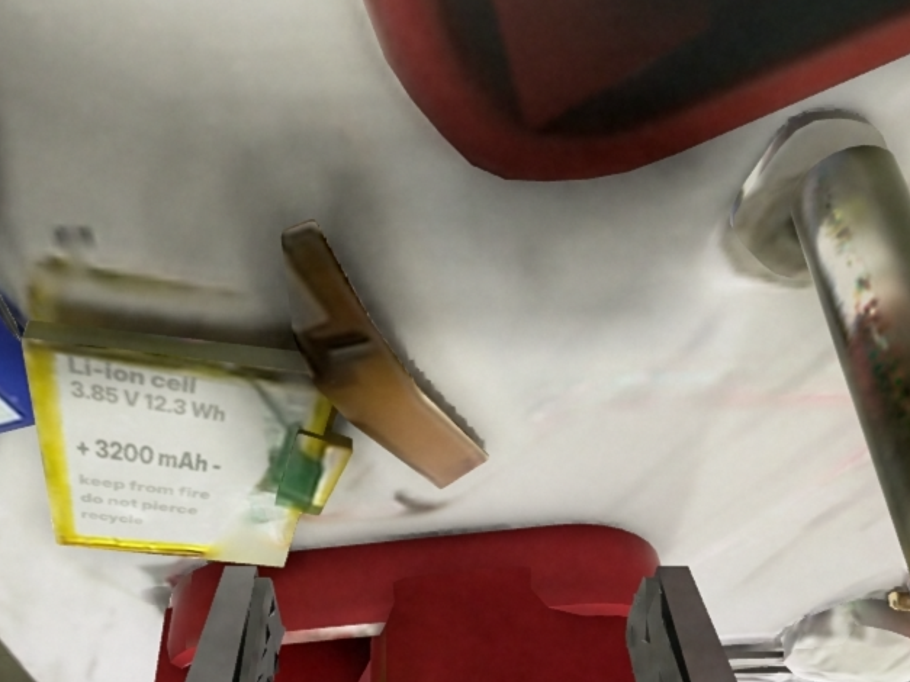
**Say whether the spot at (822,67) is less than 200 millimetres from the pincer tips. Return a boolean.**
true

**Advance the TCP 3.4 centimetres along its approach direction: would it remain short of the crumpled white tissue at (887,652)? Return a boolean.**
true

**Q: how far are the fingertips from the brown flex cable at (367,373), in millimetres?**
Looks like 63 millimetres.

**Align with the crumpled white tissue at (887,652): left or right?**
Easy: right.

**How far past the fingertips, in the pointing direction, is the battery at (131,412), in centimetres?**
6.0 centimetres more.

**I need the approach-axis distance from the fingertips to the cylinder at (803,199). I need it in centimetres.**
6.3 centimetres forward.

